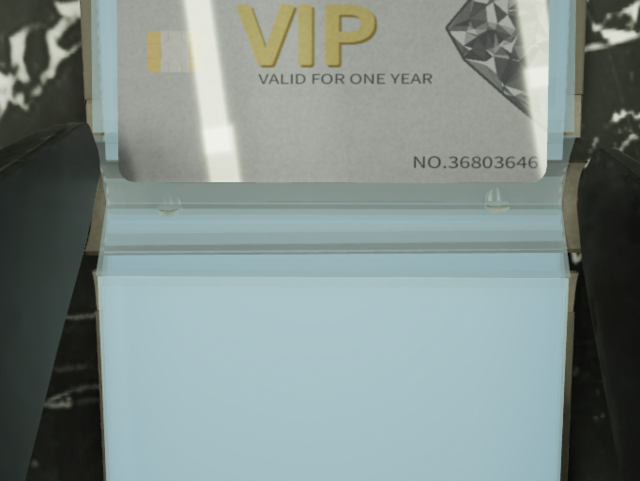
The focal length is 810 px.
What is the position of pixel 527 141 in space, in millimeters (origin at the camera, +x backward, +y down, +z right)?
(-161, -20, 41)

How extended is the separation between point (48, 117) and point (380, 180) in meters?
0.07

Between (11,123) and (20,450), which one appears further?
(11,123)

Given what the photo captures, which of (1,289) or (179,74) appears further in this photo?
(179,74)

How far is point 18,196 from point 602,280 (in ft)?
0.31

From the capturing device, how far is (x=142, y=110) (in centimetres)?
16.3

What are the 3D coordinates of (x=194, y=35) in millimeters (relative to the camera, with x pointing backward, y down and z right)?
(-162, -41, -25)

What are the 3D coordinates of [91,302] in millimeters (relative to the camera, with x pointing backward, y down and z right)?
(-183, 14, -51)

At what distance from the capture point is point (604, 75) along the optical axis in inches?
6.77

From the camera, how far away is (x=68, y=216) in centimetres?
14.1

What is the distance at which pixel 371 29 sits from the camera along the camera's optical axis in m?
0.16

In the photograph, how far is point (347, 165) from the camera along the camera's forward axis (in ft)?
0.53

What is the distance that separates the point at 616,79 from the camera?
6.77 inches

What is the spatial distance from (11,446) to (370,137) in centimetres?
8.6

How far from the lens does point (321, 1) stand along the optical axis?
161 mm

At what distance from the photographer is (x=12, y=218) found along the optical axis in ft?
0.39

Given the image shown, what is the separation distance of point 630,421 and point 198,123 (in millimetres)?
97

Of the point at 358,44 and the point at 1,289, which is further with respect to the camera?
the point at 358,44

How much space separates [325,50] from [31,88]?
0.07 m

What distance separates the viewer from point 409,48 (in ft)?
0.53
